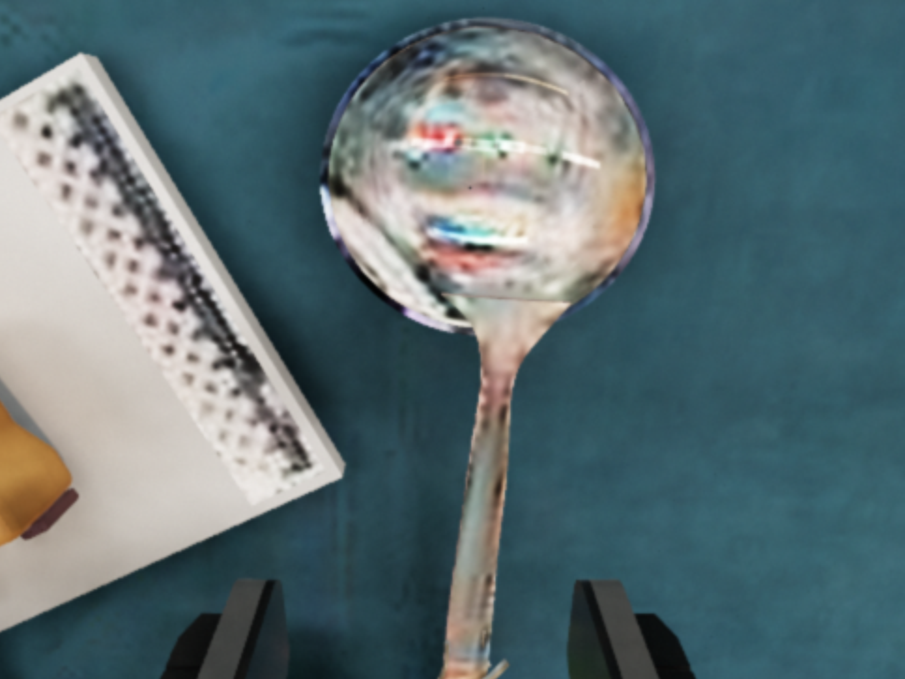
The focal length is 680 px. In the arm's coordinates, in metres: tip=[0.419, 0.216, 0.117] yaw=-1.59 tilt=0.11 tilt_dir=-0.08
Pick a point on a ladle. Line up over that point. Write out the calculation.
Ladle: at (567, 144)
Going straight down, the gripper lands at: (425, 423)
Gap right in the image ≈ 0.034 m
Gap up in the image ≈ 0.078 m
Image right, in the arm's axes = (cos(yaw), sin(yaw)) = (cos(-1.59), sin(-1.59)) = (-0.019, -1.000)
Image up, in the arm's axes = (-sin(yaw), cos(yaw)) = (1.000, -0.019)
Move = gap right × image right + gap up × image up = 0.034 × (-0.019, -1.000) + 0.078 × (1.000, -0.019) = (0.077, -0.035) m
New position = tip + move = (0.419, 0.216) + (0.077, -0.035) = (0.496, 0.181) m
Length of the move = √(0.077² + (-0.035)²) = 0.085 m
Already lined up (within 0.02 m)? 0.085 ≥ 0.02, so no
